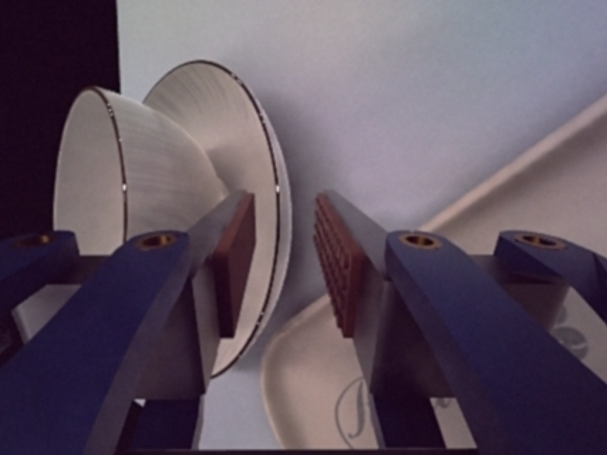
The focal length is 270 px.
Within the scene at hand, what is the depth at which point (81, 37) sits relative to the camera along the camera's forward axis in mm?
1151

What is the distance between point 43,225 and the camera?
3.139ft

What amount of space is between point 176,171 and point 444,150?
4.05 inches

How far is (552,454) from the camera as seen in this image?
0.050 ft

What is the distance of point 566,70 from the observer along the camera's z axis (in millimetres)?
90

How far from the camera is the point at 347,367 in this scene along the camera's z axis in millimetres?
127

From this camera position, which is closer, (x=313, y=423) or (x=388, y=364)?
(x=388, y=364)

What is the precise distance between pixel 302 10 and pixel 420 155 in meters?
0.10

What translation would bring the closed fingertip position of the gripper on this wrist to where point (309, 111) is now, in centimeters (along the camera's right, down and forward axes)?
(1.0, -5.8, 4.2)

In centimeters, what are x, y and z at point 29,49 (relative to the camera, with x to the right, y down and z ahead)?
(-102.1, -66.2, 94.4)

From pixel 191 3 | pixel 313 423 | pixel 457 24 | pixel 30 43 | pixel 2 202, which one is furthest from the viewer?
pixel 30 43

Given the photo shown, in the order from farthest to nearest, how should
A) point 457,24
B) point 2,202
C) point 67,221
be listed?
point 2,202, point 67,221, point 457,24

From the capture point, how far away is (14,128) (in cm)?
88.6

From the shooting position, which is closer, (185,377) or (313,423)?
(185,377)

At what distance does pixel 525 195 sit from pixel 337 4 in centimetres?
11.9

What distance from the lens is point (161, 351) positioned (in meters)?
0.04

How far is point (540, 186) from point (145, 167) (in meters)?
0.13

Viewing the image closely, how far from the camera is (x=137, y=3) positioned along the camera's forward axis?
0.26 metres

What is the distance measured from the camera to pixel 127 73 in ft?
0.91

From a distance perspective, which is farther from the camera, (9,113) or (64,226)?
(9,113)

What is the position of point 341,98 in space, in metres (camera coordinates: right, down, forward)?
(0.018, -0.062, 0.133)

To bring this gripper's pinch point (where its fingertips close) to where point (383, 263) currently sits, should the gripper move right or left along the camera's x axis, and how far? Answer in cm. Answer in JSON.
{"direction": "right", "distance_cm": 2.0}

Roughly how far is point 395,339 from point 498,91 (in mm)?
99

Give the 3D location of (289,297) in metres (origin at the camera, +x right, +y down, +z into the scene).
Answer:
(-0.009, 0.039, 0.152)

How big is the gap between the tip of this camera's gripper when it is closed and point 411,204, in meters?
0.05

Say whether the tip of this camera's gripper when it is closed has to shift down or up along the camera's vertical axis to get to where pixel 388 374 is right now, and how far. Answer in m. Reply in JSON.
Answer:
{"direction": "down", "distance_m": 0.027}

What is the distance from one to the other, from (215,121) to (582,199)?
0.17 metres
